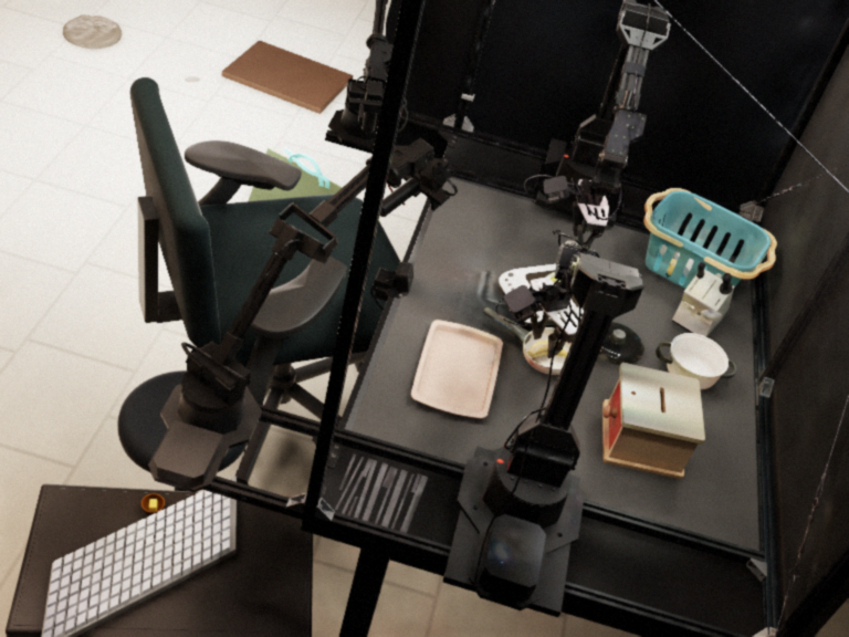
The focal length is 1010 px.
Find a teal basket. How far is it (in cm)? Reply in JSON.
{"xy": [740, 229], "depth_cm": 220.5}
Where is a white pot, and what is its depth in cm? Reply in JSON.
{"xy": [696, 358], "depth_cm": 203.3}
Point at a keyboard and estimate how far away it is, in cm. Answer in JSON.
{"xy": [185, 552], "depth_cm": 177.3}
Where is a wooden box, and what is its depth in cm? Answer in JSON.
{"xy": [633, 417], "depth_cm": 173.5}
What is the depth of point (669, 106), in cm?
234.4
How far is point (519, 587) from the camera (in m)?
1.500
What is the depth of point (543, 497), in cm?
158.1
